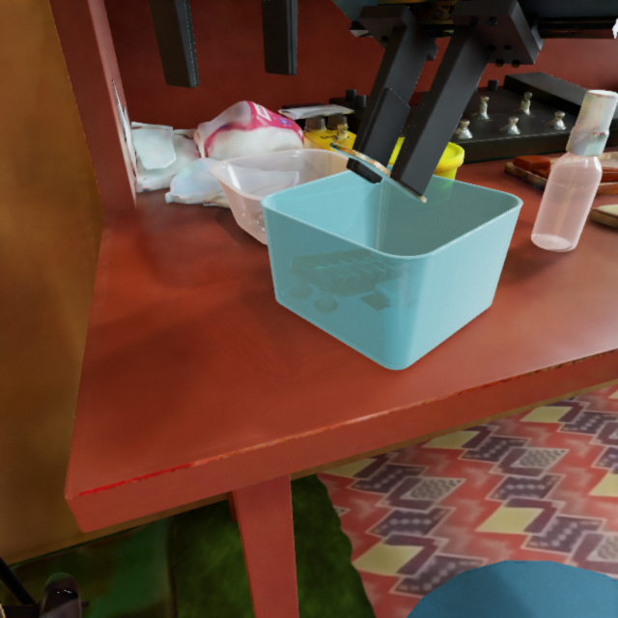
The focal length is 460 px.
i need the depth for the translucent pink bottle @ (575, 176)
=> I'd say 29.4 centimetres.
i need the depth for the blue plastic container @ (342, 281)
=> I'd say 21.1 centimetres.
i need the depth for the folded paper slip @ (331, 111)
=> I'd say 54.9 centimetres.
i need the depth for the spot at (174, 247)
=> I'd say 34.2 centimetres.
